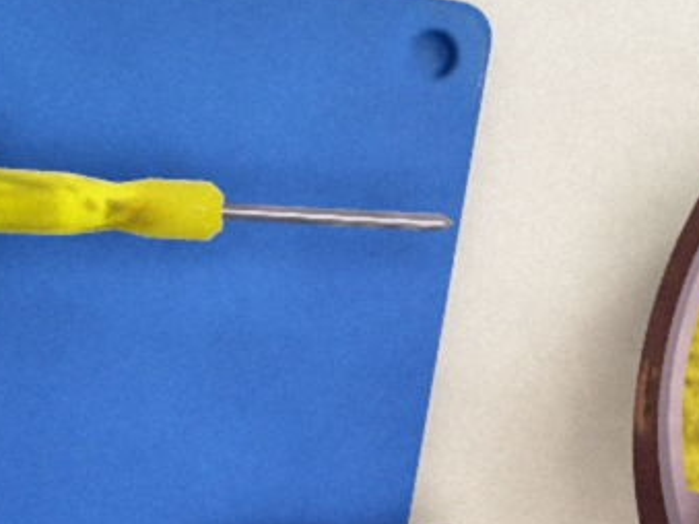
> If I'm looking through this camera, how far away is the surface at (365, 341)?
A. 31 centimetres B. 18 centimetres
B
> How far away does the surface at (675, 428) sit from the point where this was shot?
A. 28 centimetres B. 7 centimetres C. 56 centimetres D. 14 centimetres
D
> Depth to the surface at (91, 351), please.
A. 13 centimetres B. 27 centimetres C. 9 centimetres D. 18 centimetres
D
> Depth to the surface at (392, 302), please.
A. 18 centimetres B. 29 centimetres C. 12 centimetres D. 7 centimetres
A
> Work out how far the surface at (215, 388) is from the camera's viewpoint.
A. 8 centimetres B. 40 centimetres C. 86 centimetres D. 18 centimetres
D
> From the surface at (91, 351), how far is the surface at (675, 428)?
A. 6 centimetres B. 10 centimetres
B
